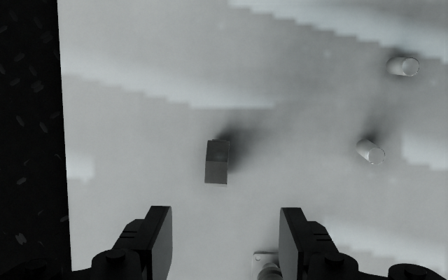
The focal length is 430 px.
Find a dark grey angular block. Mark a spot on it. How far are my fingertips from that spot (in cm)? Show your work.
Where the fingertips would meet: pixel (225, 238), depth ≈ 15.2 cm
Dark grey angular block: pixel (220, 162), depth ≈ 18.2 cm
Ahead = object depth - fingertip depth = 18.2 - 15.2 = 3.0 cm
Right of the fingertips ≈ -0.2 cm
Down from the fingertips ≈ -2.5 cm
Straight-line distance = √(ahead² + right² + down²) = √(3.0² + (-0.2)² + (-2.5)²) = 3.9 cm
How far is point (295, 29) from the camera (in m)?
0.196
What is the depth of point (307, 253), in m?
0.119
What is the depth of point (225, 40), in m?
0.198
